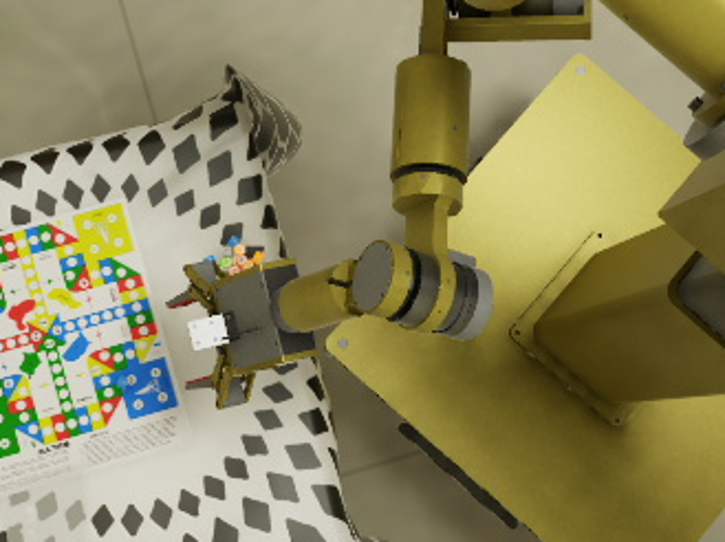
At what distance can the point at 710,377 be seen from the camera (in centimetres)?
157.6

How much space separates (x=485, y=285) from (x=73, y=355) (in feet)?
1.770

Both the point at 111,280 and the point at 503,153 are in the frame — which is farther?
the point at 503,153

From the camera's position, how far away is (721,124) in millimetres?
1048

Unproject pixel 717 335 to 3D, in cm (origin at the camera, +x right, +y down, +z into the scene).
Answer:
(31.9, 5.8, 147.0)

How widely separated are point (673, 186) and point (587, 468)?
1.214 ft

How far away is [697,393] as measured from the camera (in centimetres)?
165.5

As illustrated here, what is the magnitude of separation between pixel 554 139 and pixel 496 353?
280 millimetres

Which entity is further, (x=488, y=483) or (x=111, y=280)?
(x=488, y=483)

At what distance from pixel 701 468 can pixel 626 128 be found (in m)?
0.429

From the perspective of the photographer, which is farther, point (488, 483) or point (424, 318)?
point (488, 483)

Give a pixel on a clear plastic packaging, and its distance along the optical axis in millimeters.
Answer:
(58, 516), 1651 millimeters

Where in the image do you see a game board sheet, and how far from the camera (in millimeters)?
[45,377], 1667 millimeters

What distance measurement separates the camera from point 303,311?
136.9 cm

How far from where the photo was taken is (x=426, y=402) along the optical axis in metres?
1.958

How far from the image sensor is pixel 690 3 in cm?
105.1

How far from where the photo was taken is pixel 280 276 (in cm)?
142.9

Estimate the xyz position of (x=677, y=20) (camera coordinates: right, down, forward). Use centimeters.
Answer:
(20.7, -16.5, 106.0)

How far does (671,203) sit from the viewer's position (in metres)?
1.251
